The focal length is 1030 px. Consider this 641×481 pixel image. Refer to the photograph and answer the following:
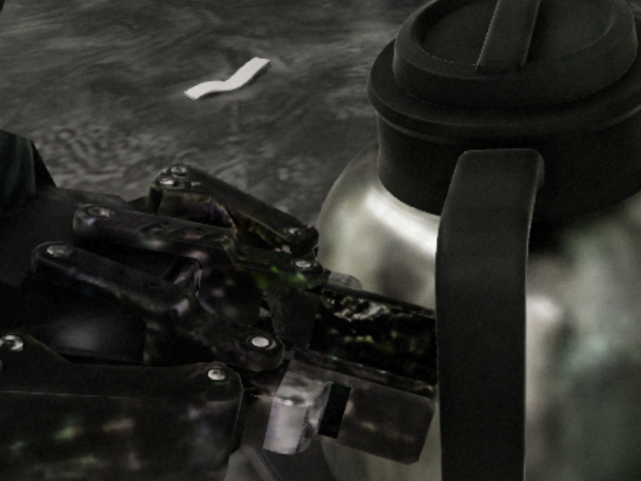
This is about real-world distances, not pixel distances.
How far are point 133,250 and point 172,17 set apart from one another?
69.2 cm

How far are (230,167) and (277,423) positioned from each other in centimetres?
44.8

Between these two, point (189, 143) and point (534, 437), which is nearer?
point (534, 437)

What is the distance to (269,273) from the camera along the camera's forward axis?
0.287 metres

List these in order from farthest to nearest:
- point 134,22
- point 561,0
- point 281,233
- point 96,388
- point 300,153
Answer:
point 134,22
point 300,153
point 561,0
point 281,233
point 96,388

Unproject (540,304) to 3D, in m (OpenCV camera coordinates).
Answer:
(0.068, 0.020, 0.313)

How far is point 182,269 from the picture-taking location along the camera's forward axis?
284 mm

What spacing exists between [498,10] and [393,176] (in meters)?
0.064

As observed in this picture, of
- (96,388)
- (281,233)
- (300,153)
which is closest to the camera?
(96,388)

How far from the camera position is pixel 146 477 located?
236 millimetres

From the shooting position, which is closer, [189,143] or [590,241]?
[590,241]

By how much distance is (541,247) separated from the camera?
317mm

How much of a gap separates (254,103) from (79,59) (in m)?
0.192

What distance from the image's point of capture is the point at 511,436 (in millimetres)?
276

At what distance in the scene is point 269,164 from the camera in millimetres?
680

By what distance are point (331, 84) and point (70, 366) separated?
575 millimetres

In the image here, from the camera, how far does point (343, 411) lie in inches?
10.32

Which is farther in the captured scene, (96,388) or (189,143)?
(189,143)

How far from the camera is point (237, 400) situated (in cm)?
23.2

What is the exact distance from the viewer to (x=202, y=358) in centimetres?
25.3

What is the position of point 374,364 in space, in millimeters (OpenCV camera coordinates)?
(15, 35, 292)

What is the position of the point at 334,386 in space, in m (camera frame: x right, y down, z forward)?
(0.004, 0.037, 0.259)

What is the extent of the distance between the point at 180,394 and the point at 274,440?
3.1cm
